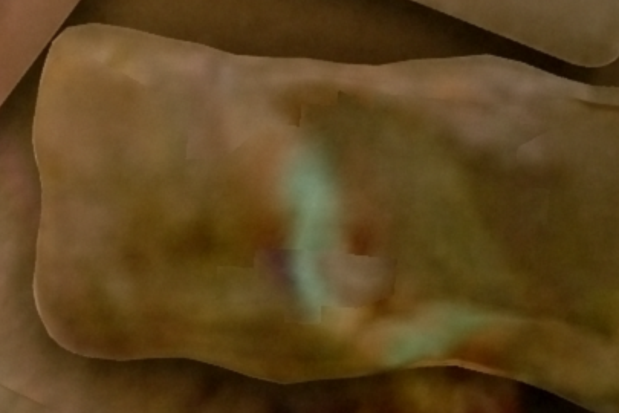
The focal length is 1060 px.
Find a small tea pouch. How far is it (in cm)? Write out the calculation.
Pixel: (526, 173)
Endpoints: (351, 377), (386, 64)
Span in pixels = sqrt((386 - 351)^2 + (377 - 64)^2) = 315 px
True span: about 3.1 cm
Depth = focal length * true span / span in pixels = 1060 * 3.1 / 315 = 10.4 cm
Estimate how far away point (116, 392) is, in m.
0.109
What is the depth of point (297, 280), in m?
0.103
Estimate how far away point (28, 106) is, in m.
0.127
